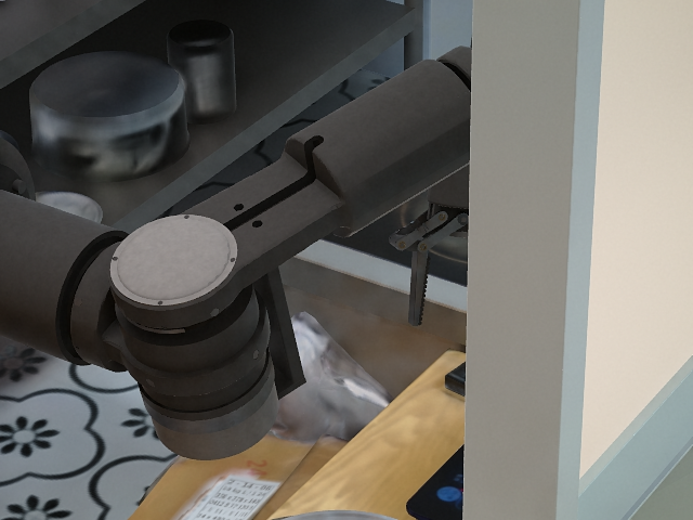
Checking: how far is the steel pot @ (97,101) from my camera right now in metres? Number only.
3.90
Find which of the surface at (227,452) and the surface at (351,485) lies farther from the camera.
surface at (351,485)
What's the depth to the surface at (104,272) in metres? Number only.
1.58
What's the depth to the surface at (405,120) in metres? Number only.
1.58
Is it the surface at (47,197) or the surface at (334,238) that's closer to the camera?
surface at (334,238)
what depth is the surface at (179,492) at
In metres, please. Number only.
2.54
How much is the distance from the surface at (227,452) to the steel pot @ (97,101) in metres? Number only.
2.35
